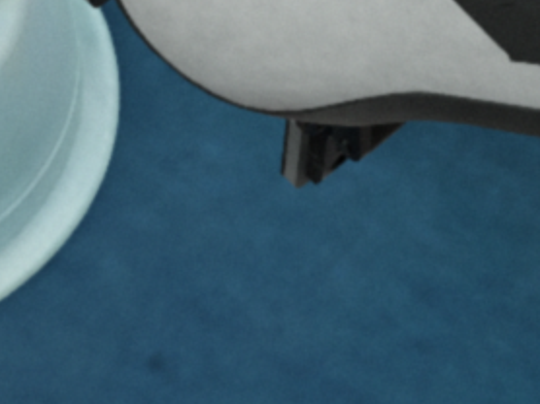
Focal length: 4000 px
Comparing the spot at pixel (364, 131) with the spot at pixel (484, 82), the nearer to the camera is the spot at pixel (484, 82).
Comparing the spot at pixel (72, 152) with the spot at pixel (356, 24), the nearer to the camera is the spot at pixel (356, 24).
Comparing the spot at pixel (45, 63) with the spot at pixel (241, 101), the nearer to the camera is the spot at pixel (241, 101).
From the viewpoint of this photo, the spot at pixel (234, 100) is 0.99m away.
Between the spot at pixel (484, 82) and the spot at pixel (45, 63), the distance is 0.65m.
